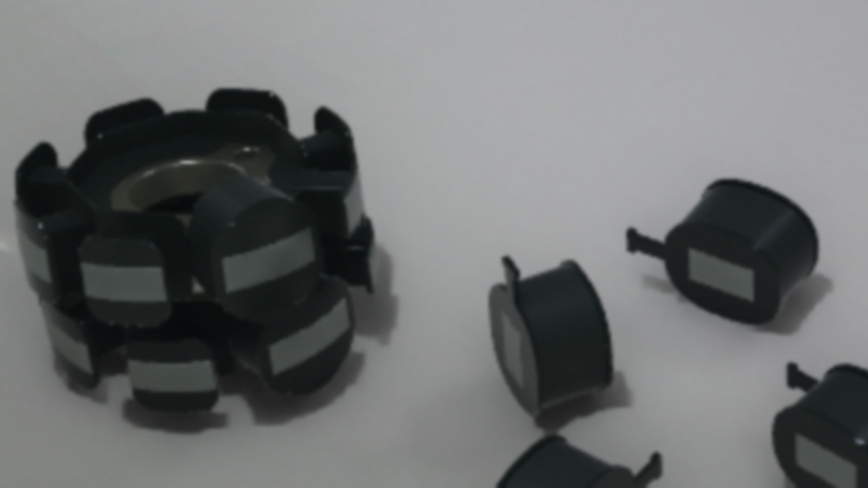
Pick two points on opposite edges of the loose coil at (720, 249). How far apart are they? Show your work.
Physical size ≈ 3.5 cm
Edge pixels: (683, 295), (769, 189)
Apparent size = √((769 − 683)² + (295 − 189)²) = 136 px
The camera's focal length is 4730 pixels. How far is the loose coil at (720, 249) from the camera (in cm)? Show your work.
Depth = focal length × physical size / apparent size = 4730 × 3.5 / 136 = 121.7 cm
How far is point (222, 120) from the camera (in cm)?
118.0
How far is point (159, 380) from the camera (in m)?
1.149
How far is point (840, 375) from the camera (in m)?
1.123
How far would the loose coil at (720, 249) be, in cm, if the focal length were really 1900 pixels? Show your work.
Depth = focal length × physical size / apparent size = 1900 × 3.5 / 136 = 48.9 cm
